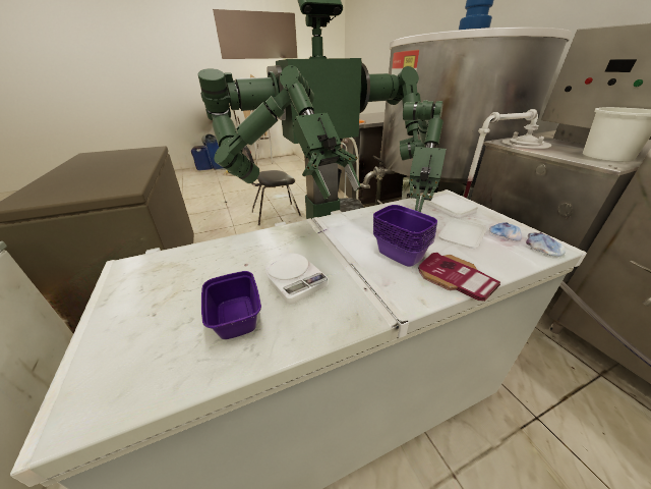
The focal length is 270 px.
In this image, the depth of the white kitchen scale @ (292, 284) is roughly 71.8 cm.
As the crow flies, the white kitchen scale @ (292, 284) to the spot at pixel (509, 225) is 78.2 cm.
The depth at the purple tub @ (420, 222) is 82.1 cm.
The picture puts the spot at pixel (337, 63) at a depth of 101.0 cm.
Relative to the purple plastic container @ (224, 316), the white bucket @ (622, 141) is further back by 52.5 cm.
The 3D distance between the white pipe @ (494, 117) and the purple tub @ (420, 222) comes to 93.0 cm.
